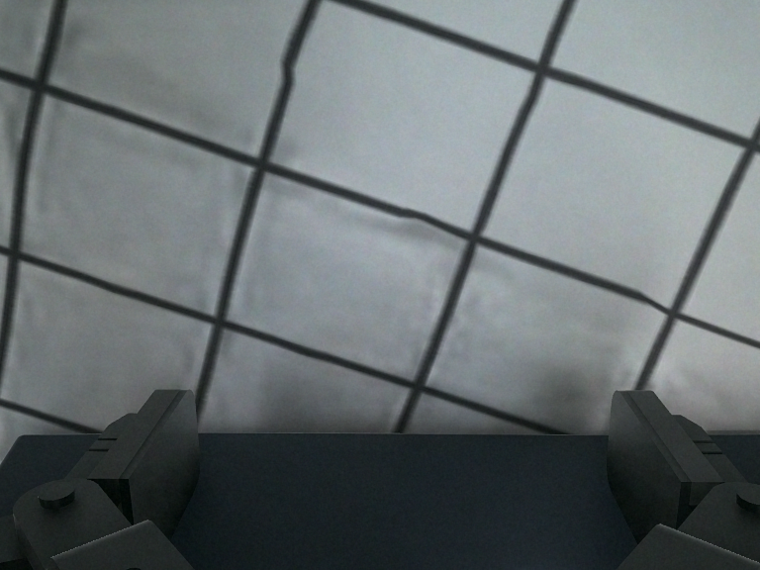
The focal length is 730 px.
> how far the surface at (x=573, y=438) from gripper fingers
4.1 centimetres
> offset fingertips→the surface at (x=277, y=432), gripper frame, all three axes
2.9 centimetres left; 0.9 centimetres down; 0.9 centimetres forward
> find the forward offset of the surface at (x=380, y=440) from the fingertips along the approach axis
0.6 centimetres
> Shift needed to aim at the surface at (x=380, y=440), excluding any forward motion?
0.5 centimetres left; 0.9 centimetres down
